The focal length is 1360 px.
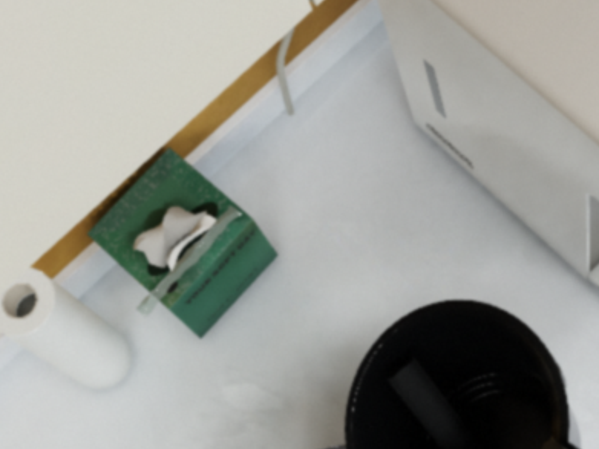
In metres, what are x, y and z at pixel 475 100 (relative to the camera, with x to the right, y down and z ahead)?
(0.149, -0.105, 1.150)

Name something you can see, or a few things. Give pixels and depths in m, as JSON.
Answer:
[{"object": "white paper towel roll", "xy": [103, 359], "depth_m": 1.320}, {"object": "dark grey bar", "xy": [454, 434], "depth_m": 1.036}, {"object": "grey water dispenser", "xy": [513, 8], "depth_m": 1.008}, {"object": "green tissue box", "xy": [193, 281], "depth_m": 1.280}]

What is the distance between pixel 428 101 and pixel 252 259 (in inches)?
9.20

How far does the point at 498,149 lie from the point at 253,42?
0.58 metres

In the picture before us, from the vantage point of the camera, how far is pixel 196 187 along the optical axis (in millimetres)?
1311

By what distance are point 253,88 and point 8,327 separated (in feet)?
1.21

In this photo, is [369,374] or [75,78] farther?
[369,374]

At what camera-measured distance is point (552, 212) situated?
4.025ft

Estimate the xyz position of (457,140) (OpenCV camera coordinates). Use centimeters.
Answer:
(15.2, -8.1, 131.4)

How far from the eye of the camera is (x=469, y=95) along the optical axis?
3.790ft

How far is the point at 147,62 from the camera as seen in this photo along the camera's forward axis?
616 millimetres

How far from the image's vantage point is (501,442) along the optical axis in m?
1.09

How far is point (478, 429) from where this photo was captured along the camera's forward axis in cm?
109.8

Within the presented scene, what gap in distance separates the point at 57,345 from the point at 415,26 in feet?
1.40

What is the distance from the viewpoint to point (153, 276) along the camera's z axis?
129.0cm

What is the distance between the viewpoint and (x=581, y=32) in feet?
3.25
